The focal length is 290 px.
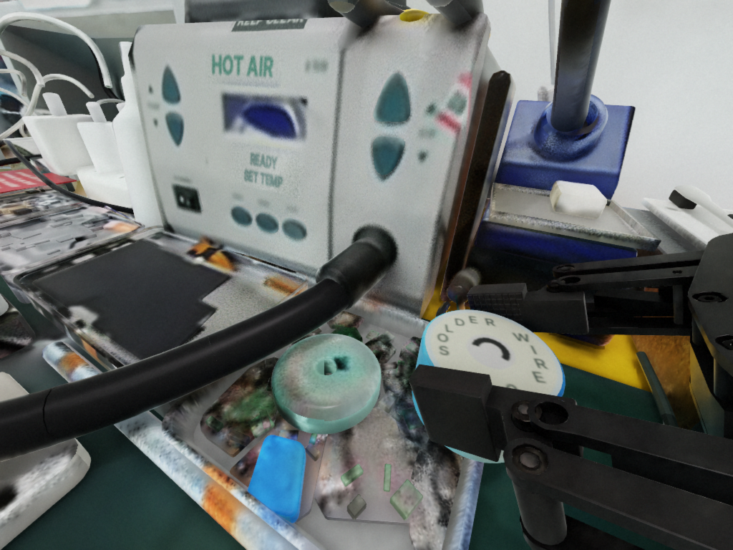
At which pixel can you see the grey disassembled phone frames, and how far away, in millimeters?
(91, 226), 206 millimeters

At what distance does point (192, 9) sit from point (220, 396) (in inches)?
7.58

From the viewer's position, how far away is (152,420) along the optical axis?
0.102 m

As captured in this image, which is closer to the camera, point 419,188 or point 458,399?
point 458,399

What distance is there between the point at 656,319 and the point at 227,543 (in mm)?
138

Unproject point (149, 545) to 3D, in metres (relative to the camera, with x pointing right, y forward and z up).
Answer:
(-0.060, 0.080, -0.075)

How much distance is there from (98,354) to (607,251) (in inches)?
8.92

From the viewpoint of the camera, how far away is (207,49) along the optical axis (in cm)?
14.4

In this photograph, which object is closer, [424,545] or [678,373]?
[424,545]

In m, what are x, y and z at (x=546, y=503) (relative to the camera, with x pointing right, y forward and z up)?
(0.027, 0.044, -0.034)

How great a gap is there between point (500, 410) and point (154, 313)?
0.478 ft

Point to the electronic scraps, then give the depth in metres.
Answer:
(231,412), 0.107 metres

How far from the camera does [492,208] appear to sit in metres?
0.151

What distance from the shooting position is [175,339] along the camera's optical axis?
0.120 metres

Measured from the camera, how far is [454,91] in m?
0.105

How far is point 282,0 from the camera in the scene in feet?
0.423

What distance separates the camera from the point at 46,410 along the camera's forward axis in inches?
3.12

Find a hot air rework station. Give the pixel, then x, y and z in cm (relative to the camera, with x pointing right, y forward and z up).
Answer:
(347,146), at (-0.8, 12.9, 5.7)

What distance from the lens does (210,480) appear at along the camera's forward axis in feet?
0.283

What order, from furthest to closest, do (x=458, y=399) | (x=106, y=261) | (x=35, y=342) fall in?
(x=106, y=261) > (x=35, y=342) > (x=458, y=399)
